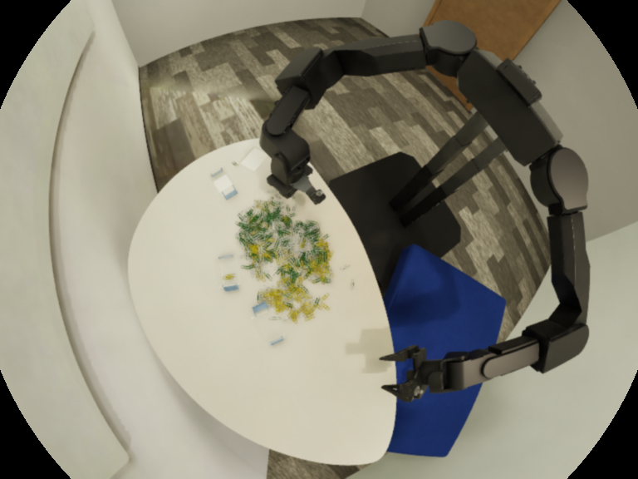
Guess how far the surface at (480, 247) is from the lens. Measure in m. approx. 1.44 meters
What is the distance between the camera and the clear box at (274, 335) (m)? approx. 0.56 meters
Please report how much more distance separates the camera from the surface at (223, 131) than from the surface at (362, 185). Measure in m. approx. 0.26 meters
